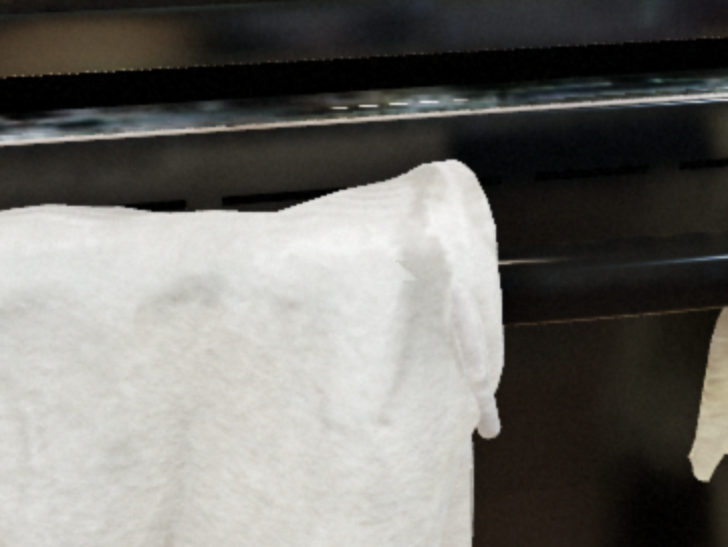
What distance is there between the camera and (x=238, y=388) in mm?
381

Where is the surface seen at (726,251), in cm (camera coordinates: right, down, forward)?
(12.4, -0.8, 38.8)

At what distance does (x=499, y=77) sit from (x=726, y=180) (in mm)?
99

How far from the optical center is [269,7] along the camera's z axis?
38.4 centimetres

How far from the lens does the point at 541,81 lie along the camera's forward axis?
0.43m

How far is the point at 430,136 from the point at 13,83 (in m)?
0.14

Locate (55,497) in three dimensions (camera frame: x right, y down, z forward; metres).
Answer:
(-0.106, 0.077, 0.399)

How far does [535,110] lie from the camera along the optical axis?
41.5 cm

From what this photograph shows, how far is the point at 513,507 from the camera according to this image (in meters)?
0.52

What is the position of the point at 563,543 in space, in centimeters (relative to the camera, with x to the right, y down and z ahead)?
(9.5, 12.8, 53.8)

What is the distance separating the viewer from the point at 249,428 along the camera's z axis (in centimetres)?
38.6

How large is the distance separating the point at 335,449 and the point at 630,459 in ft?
0.63

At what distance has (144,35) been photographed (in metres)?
0.38

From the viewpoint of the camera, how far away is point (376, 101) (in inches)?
16.21

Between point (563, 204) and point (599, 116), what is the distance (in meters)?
0.04

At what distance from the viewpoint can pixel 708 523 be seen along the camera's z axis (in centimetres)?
54.7

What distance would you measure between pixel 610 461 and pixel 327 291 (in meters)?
0.21
